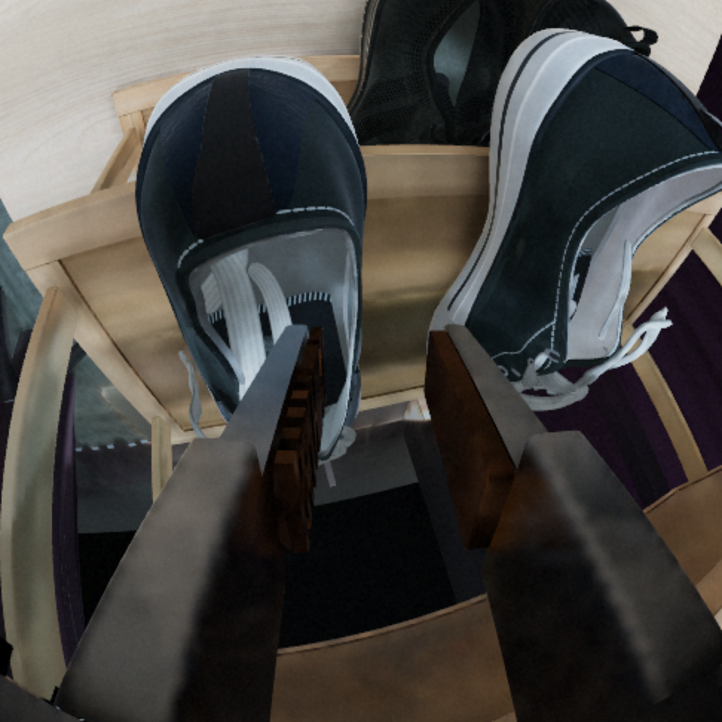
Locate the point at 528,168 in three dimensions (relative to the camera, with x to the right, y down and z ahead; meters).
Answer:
(0.056, -0.064, 0.108)

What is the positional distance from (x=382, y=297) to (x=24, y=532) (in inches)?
7.83

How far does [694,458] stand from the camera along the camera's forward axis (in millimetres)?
251

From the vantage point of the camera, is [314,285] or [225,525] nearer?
[225,525]

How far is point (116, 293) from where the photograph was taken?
0.151 meters

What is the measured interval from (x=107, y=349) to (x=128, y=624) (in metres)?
0.204

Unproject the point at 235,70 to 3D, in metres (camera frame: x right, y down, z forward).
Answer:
(-0.029, -0.066, 0.065)

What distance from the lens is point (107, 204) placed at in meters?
0.112

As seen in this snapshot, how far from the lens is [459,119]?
255 mm

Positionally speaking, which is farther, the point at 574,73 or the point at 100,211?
the point at 100,211

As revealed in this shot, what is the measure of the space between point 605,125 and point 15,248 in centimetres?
21.7

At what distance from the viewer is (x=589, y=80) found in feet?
0.250

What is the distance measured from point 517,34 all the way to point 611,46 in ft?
0.380

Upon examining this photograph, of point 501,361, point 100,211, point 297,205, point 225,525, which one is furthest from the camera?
point 501,361

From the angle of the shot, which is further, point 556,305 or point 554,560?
point 556,305

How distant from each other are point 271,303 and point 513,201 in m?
0.096

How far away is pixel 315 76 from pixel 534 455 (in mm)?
99

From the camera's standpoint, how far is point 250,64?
0.068m

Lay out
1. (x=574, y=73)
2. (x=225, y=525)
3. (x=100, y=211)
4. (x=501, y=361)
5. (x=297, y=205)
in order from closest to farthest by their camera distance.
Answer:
1. (x=225, y=525)
2. (x=297, y=205)
3. (x=574, y=73)
4. (x=100, y=211)
5. (x=501, y=361)

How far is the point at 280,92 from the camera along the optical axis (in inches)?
2.55

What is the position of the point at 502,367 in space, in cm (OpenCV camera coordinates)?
(7.0, 0.4, 17.8)

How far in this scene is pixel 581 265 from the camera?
15.3 centimetres

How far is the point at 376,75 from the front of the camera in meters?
0.202
